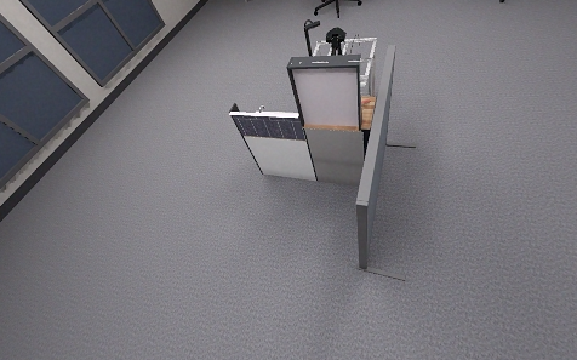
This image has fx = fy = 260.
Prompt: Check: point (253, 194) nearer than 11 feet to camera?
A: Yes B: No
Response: A

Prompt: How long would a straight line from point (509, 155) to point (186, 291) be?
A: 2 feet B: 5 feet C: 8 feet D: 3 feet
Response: C

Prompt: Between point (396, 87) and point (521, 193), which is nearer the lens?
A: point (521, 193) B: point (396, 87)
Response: A

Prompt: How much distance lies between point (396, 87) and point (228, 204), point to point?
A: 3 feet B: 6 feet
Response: B

